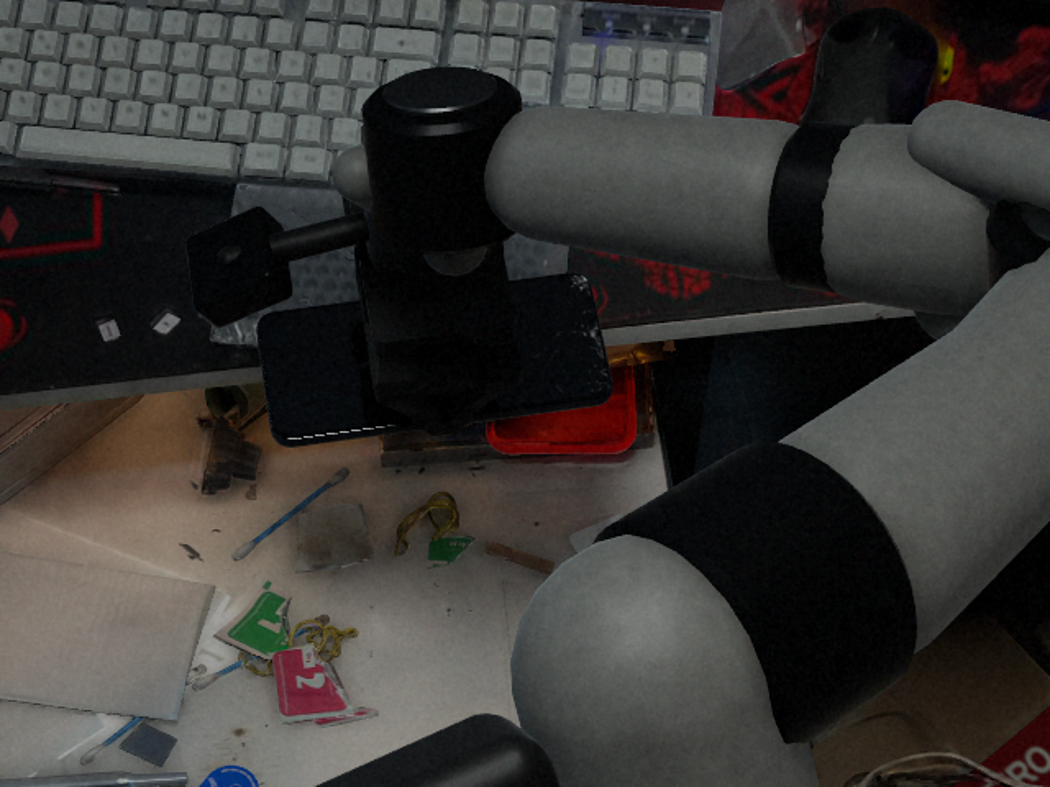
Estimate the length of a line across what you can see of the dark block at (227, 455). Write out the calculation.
Actual size ≈ 2.9 cm
Opposite edges: (208, 455), (260, 455)
Apparent size = 260 - 208 = 52 px
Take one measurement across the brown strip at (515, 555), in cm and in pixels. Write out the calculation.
Actual size ≈ 3.9 cm
Opposite edges: (485, 546), (553, 568)
Apparent size = sqrt((553 - 485)^2 + (568 - 546)^2) = 71 px
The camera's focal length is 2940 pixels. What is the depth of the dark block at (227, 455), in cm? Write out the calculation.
Depth = focal length * actual size / apparent size = 2940 * 2.9 / 52 = 164.0 cm
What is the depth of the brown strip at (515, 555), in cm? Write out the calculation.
Depth = focal length * actual size / apparent size = 2940 * 3.9 / 71 = 161.5 cm
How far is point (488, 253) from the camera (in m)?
1.333
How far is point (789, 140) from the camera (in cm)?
110.3
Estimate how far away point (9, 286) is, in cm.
150.1
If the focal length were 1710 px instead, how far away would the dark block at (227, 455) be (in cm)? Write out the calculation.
Depth = focal length * actual size / apparent size = 1710 * 2.9 / 52 = 95.4 cm
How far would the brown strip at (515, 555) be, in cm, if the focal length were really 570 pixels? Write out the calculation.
Depth = focal length * actual size / apparent size = 570 * 3.9 / 71 = 31.3 cm
